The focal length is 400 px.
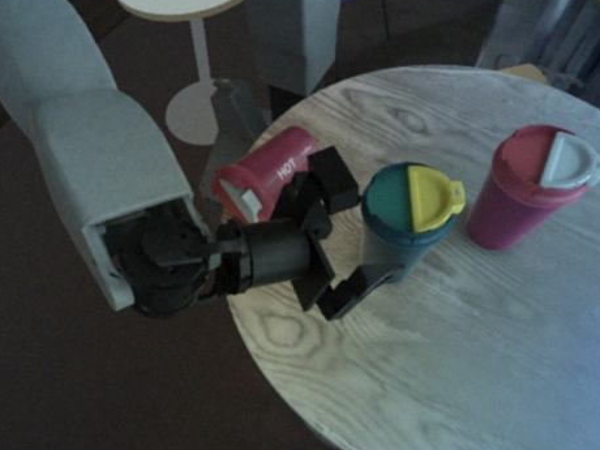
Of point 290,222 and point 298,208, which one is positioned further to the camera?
point 290,222

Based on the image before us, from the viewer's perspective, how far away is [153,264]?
0.904 ft

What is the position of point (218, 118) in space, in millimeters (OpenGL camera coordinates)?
(-284, 366, -1379)

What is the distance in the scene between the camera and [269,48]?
0.989 metres

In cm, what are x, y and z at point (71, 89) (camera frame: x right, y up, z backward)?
(-18.8, 11.1, -32.0)

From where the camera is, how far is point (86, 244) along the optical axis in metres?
0.276

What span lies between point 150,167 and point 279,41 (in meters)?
0.740

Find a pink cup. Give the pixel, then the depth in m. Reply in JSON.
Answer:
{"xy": [495, 223], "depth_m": 0.447}

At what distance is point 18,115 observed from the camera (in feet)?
1.072

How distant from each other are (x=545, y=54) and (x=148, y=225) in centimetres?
190.6

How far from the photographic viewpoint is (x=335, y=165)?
0.296m

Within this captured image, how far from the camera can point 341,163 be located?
29.7cm

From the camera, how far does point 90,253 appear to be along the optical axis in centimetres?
27.7

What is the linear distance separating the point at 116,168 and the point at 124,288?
9.2cm

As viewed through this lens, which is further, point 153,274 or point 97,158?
point 97,158

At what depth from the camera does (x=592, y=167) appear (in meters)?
0.380

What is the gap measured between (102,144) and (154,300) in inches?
4.99

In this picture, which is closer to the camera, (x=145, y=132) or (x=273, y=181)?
(x=145, y=132)
